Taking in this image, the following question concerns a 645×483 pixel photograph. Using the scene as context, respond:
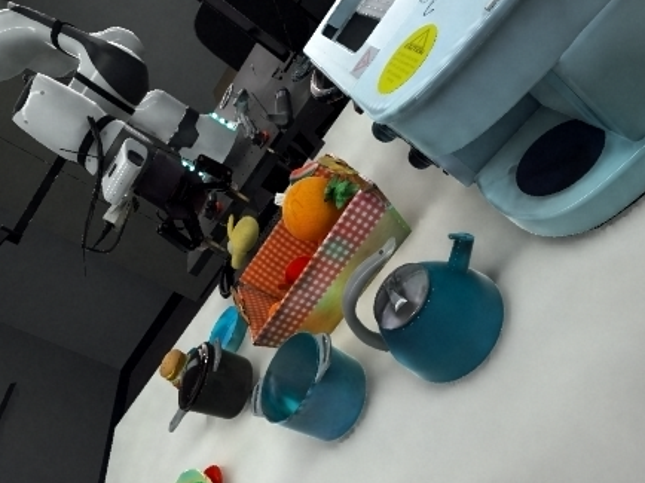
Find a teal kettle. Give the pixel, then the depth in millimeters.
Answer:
(455,342), 445 millimeters

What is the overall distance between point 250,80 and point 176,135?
2.317 feet

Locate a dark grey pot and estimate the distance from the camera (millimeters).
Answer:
[232,369], 759 millimeters

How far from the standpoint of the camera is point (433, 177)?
0.677 metres

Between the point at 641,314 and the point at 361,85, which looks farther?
the point at 361,85

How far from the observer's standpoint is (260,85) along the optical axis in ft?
5.281

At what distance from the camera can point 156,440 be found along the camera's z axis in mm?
1011

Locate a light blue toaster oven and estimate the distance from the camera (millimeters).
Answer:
(540,89), 462 millimeters

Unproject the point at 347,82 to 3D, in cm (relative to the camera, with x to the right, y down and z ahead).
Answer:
(2.2, -16.0, 50.3)

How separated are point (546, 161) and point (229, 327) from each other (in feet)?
2.306

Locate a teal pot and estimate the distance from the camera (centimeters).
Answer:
(315,378), 51.3 centimeters

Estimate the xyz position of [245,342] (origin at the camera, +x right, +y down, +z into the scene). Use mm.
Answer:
(-148, 192, 893)

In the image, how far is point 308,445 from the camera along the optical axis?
1.957 feet

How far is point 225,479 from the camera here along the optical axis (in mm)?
710

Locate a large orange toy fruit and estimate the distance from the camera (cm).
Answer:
(308, 217), 67.0 cm

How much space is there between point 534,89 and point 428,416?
0.324 metres

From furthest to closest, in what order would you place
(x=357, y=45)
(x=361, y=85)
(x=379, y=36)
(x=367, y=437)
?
(x=357, y=45), (x=367, y=437), (x=379, y=36), (x=361, y=85)

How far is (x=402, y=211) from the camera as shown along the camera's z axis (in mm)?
695

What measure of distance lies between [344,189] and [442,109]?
0.260 metres

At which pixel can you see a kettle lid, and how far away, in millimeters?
(393, 299), 464 millimeters

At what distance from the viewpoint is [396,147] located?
0.803m

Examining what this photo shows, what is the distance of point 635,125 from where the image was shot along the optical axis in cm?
39.4

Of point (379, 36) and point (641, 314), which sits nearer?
point (641, 314)
